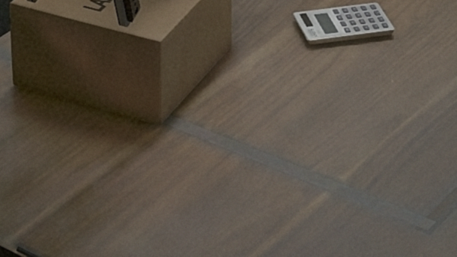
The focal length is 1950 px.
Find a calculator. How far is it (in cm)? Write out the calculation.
Position in the image: (357, 22)
Edges: (300, 28), (387, 17)
Size in the image = √((387 - 300)² + (28 - 17)²) = 88 px
Actual size ≈ 8.7 cm
Depth = focal length · actual size / size in the image = 1950 · 8.7 / 88 = 192.8 cm
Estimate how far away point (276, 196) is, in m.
1.644
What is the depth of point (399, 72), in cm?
180.7
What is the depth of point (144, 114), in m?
1.742
